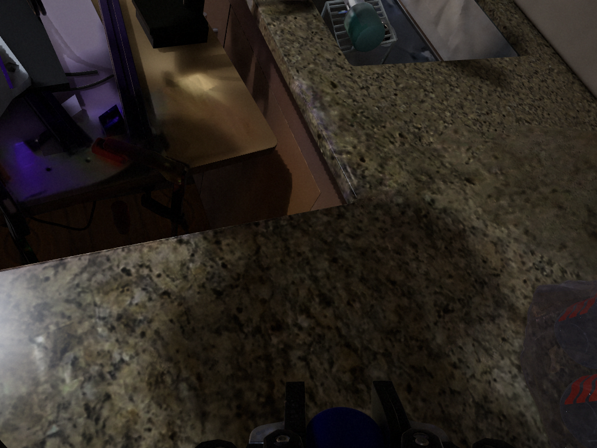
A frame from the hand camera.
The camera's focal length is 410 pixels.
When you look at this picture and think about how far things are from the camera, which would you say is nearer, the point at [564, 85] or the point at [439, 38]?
Should be the point at [564, 85].
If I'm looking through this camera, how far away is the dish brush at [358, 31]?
I'd say 60.2 cm.
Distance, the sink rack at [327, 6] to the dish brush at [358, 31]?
roughly 11.2 cm
